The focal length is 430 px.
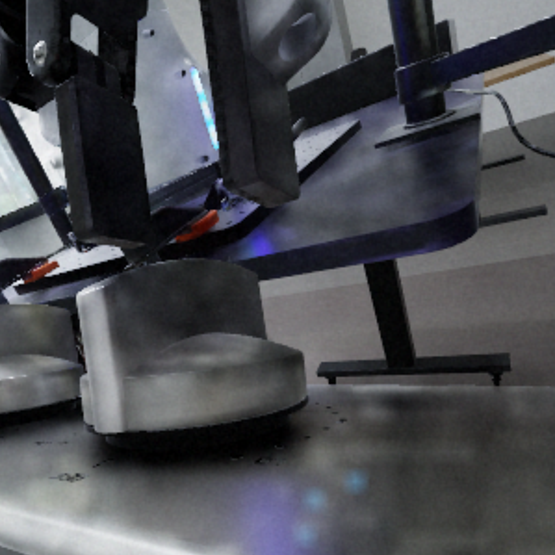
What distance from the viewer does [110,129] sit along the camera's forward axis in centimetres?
10.8

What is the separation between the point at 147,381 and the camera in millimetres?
70

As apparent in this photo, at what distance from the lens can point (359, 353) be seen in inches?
71.34

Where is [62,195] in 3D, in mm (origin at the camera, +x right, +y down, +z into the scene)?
(-333, -116, 615)

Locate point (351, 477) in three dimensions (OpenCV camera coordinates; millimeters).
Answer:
(8, 27, 55)

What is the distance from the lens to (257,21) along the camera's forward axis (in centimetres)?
8.5

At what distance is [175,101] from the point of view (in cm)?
42.8

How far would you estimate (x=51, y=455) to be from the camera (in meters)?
0.074

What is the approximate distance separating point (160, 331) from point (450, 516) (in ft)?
0.189

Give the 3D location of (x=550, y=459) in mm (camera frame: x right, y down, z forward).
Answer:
(33, 24, 58)

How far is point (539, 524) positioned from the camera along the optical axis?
41 millimetres

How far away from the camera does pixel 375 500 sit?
0.156 feet

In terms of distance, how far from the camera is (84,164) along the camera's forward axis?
0.098 metres
